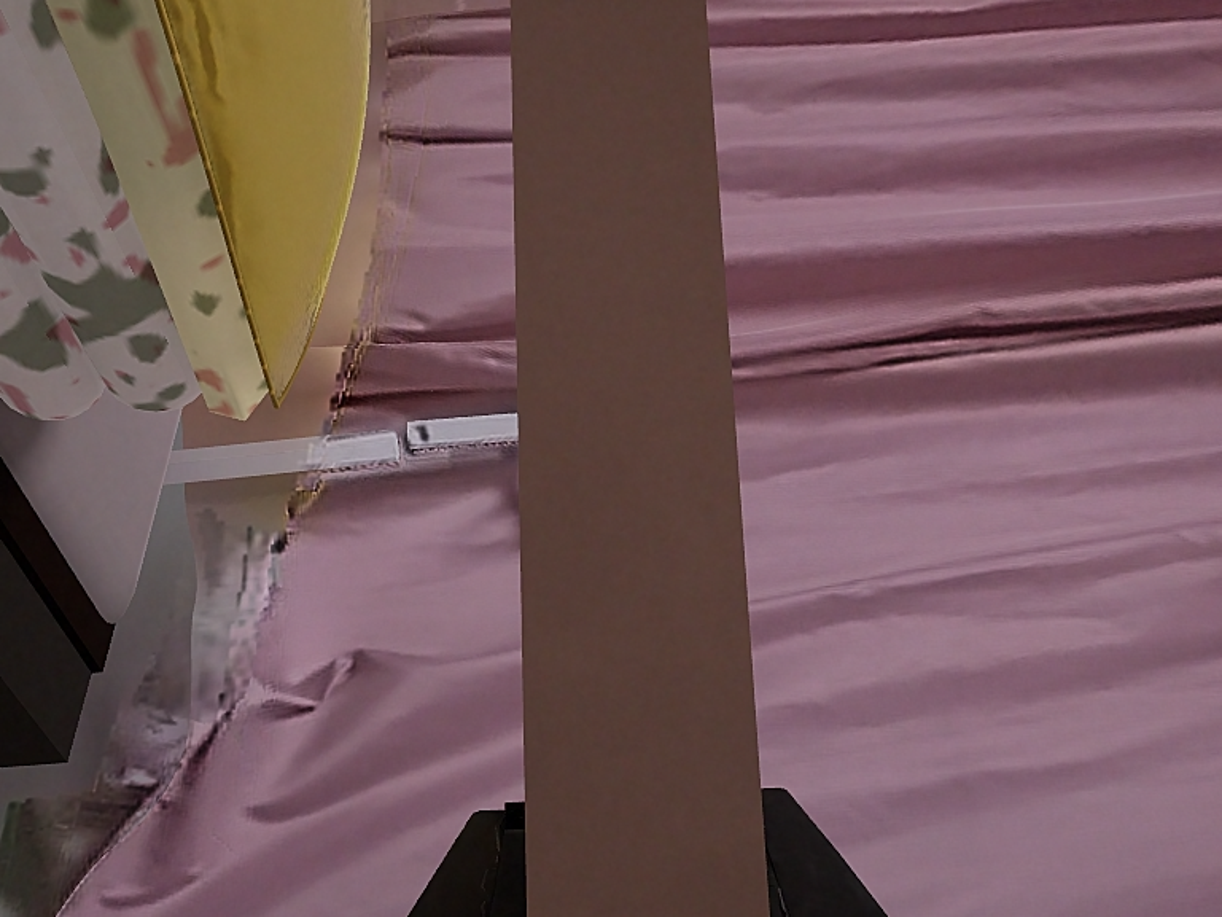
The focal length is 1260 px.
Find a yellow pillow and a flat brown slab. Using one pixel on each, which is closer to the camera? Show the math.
Yellow pillow: at (258, 171), depth: about 78.7 cm
Flat brown slab: at (599, 573), depth: about 7.3 cm
Depths: 7.3 < 78.7
Closer: flat brown slab
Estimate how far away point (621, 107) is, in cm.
8.2
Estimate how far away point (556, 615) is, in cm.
7.3
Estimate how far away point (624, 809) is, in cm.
7.0
